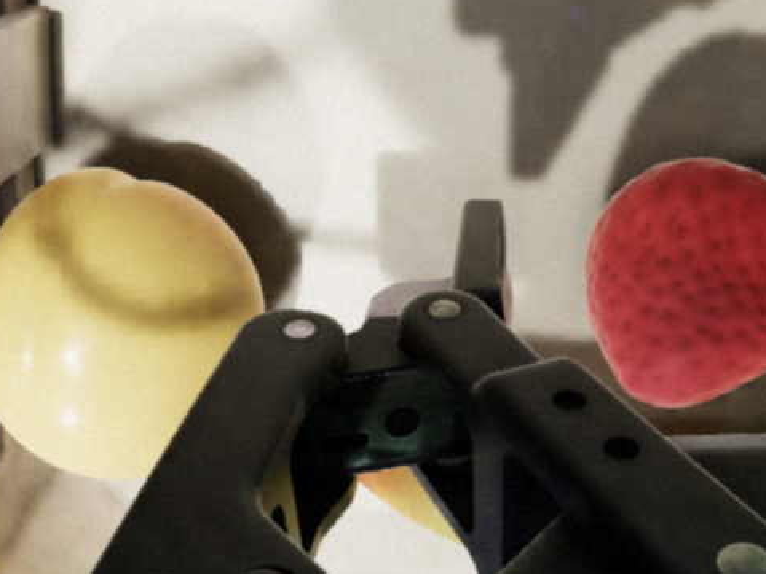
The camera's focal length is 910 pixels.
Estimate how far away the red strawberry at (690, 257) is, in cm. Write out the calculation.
Actual span ≈ 4.0 cm
Edge pixels: (647, 170), (751, 379)
Span in pixels = √((751 − 647)² + (379 − 170)²) = 233 px
Depth = focal length × actual span / span in pixels = 910 × 4.0 / 233 = 15.6 cm
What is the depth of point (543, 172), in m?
0.181
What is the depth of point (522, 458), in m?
0.090
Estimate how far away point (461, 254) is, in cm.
13.7
